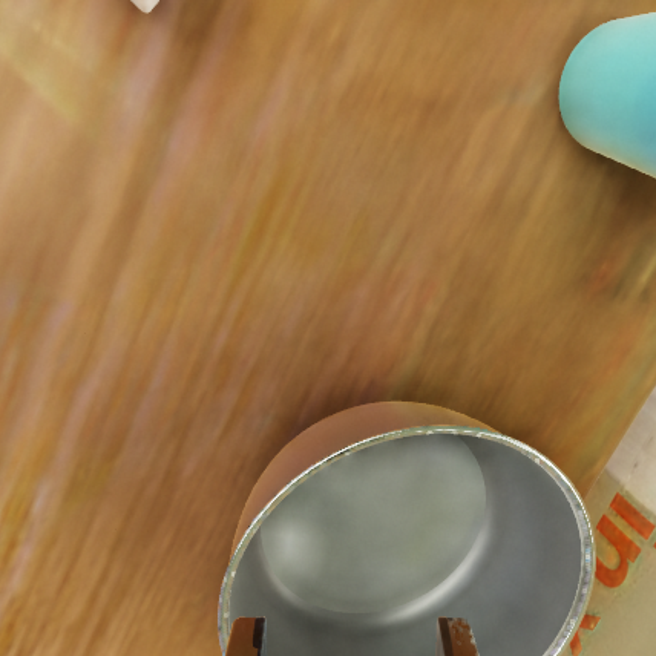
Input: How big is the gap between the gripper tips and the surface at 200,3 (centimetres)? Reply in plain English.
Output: My estimate: 17.1 centimeters.
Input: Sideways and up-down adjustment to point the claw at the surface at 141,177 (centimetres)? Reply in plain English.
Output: 5.9 centimeters left and 10.7 centimeters up should do it.
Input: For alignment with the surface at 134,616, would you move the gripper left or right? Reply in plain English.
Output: My answer: left.
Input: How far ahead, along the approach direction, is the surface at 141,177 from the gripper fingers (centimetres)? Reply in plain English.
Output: Something like 7.1 centimeters.
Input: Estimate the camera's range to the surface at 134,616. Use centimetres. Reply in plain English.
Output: About 28.5 centimeters from the camera.
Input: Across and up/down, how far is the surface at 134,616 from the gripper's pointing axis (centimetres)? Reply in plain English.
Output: To center the surface at 134,616 on the tool axis, the gripper moves 7.5 centimeters left and 4.4 centimeters down.
